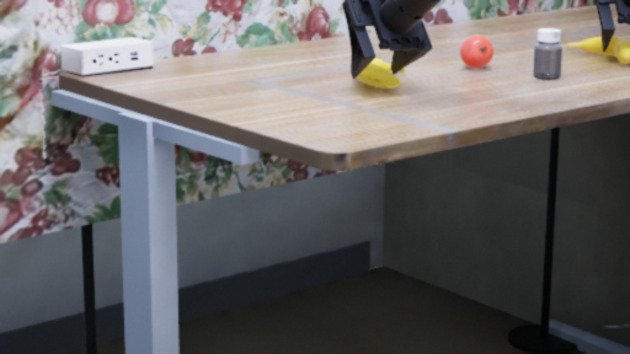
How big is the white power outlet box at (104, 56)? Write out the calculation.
Physical size ≈ 15.4 cm
Edges: (61, 62), (152, 51)
Apparent size = √((152 - 61)² + (62 - 51)²) = 92 px
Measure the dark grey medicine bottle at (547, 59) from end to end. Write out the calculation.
Physical size ≈ 6.0 cm
Edges: (546, 79), (548, 43)
Apparent size = √((548 - 546)² + (79 - 43)²) = 36 px
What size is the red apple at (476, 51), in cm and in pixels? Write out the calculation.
Physical size ≈ 5.6 cm
Edges: (465, 63), (488, 39)
Apparent size = √((488 - 465)² + (63 - 39)²) = 33 px
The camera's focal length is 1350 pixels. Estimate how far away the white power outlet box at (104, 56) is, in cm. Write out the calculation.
Depth = focal length × physical size / apparent size = 1350 × 15.4 / 92 = 226.0 cm
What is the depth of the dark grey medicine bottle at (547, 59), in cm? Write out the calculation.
Depth = focal length × physical size / apparent size = 1350 × 6.0 / 36 = 225.0 cm
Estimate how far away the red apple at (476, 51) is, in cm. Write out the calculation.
Depth = focal length × physical size / apparent size = 1350 × 5.6 / 33 = 229.1 cm
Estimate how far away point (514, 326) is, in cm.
351.6
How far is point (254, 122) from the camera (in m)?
1.91
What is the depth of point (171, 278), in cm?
211.2
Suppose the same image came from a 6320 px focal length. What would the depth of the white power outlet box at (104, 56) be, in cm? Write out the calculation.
Depth = focal length × physical size / apparent size = 6320 × 15.4 / 92 = 1057.9 cm
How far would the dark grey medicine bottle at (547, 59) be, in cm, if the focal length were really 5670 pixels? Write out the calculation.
Depth = focal length × physical size / apparent size = 5670 × 6.0 / 36 = 945.0 cm
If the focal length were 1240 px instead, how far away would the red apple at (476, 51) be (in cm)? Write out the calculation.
Depth = focal length × physical size / apparent size = 1240 × 5.6 / 33 = 210.4 cm
